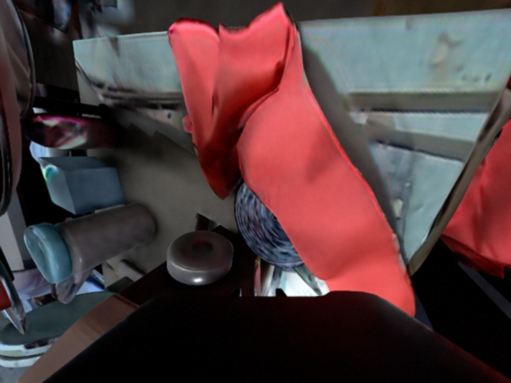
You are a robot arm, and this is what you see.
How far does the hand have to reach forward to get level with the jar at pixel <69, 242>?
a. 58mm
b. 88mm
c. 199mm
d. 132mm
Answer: b.
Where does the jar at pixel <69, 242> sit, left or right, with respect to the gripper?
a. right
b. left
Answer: b.
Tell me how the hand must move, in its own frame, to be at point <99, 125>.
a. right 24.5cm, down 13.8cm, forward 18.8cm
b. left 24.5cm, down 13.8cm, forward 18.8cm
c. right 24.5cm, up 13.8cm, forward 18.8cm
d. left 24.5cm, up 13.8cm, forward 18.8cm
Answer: d.
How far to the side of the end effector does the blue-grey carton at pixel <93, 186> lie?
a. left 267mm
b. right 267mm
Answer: a.
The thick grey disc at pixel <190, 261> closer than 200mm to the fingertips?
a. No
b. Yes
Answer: b.
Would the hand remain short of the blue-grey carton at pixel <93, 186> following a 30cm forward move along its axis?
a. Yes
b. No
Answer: b.
